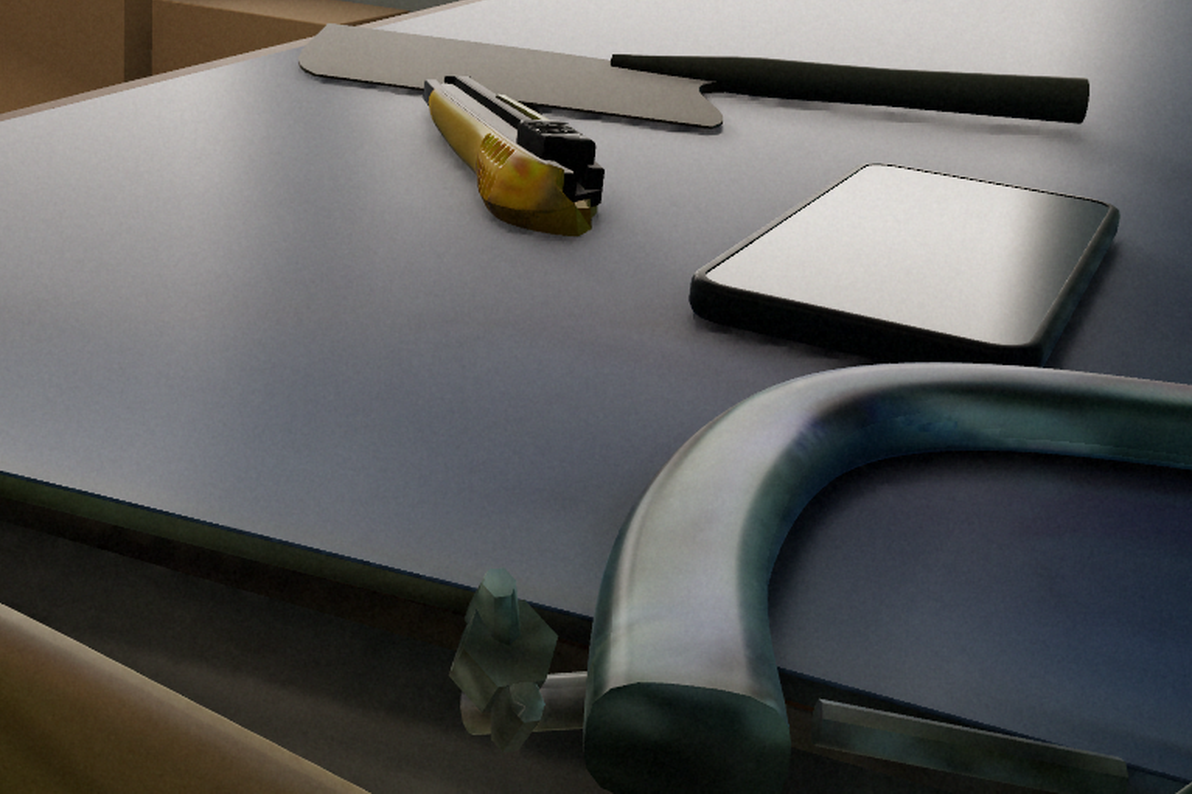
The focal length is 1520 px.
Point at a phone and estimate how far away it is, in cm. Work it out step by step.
Pixel: (920, 240)
Endpoints: (746, 238), (1081, 296)
Apparent size = √((1081 - 746)² + (296 - 238)²) = 340 px
Real size ≈ 7.8 cm
Distance = focal length · real size / apparent size = 1520 · 7.8 / 340 = 34.9 cm
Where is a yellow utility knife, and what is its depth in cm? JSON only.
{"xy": [550, 157], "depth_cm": 41.5}
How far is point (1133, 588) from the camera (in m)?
0.231
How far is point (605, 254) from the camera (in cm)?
38.8
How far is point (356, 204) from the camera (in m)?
0.413
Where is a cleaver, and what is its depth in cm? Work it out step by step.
Pixel: (373, 50)
Endpoints: (298, 60), (1084, 116)
Apparent size = √((1084 - 298)² + (116 - 60)²) = 788 px
Real size ≈ 30.5 cm
Distance = focal length · real size / apparent size = 1520 · 30.5 / 788 = 58.8 cm
